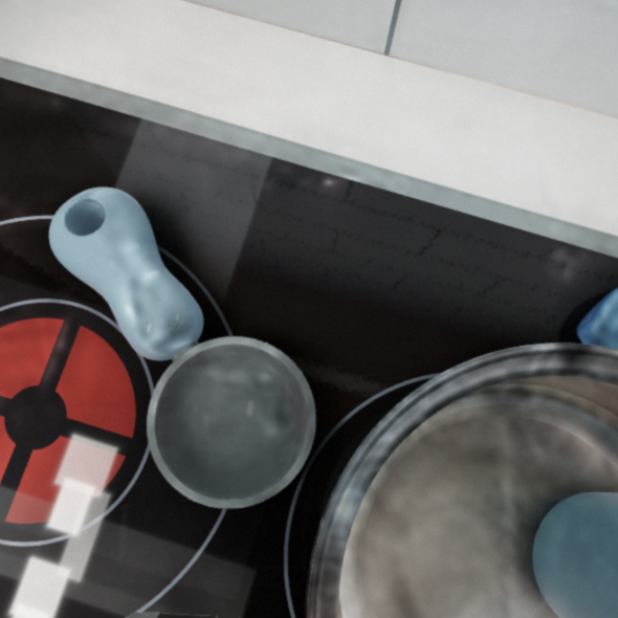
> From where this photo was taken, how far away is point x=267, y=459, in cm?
11.4 cm
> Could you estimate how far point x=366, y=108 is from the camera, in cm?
14.6 cm
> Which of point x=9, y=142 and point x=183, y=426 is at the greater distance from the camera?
Point x=9, y=142
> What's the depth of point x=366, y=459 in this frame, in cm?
9.2 cm
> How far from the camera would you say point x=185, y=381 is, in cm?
11.4 cm
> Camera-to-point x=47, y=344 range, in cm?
12.4 cm
